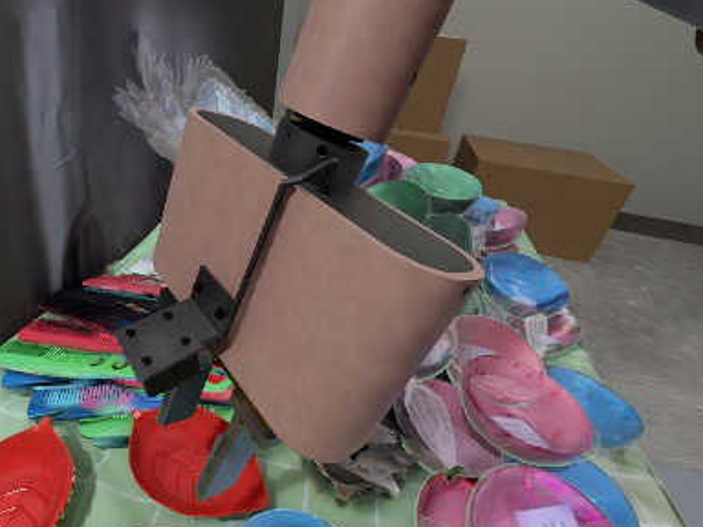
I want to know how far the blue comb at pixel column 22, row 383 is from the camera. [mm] 287 millimeters
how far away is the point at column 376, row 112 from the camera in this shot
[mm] 138 millimeters
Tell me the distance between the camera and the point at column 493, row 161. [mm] 1503 millimeters
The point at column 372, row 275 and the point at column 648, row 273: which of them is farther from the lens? The point at column 648, row 273
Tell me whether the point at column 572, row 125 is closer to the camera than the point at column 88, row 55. No
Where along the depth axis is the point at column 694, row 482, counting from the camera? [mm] 826 millimeters
